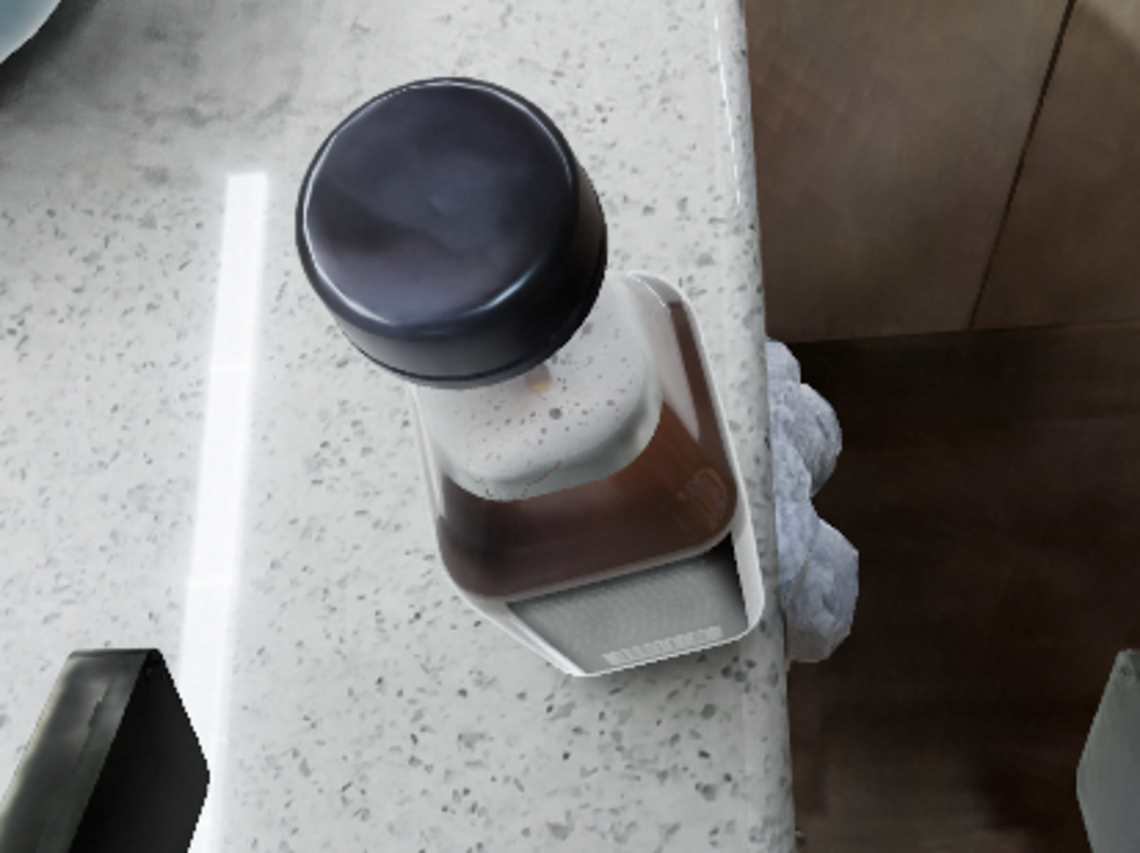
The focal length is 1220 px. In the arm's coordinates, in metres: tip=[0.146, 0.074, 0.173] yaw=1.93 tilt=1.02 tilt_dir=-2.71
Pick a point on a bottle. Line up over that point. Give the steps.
Bottle: at (558, 547)
Where the gripper would land: (744, 755)
Gap right in the image ≈ -0.028 m
Gap up in the image ≈ 0.031 m
Image right, in the arm's axes = (cos(yaw), sin(yaw)) = (cos(1.93), sin(1.93)) = (-0.352, 0.936)
Image up, in the arm's axes = (-sin(yaw), cos(yaw)) = (-0.936, -0.352)
Move = gap right · image right + gap up · image up = -0.028 · (-0.352, 0.936) + 0.031 · (-0.936, -0.352) = (-0.019, -0.037) m
Target = tip + move = (0.146, 0.074) + (-0.019, -0.037) = (0.127, 0.037) m
Distance to move = √((-0.019)² + (-0.037)²) = 0.042 m
Lined up already (within 0.02 m)? 0.042 ≥ 0.02, so no
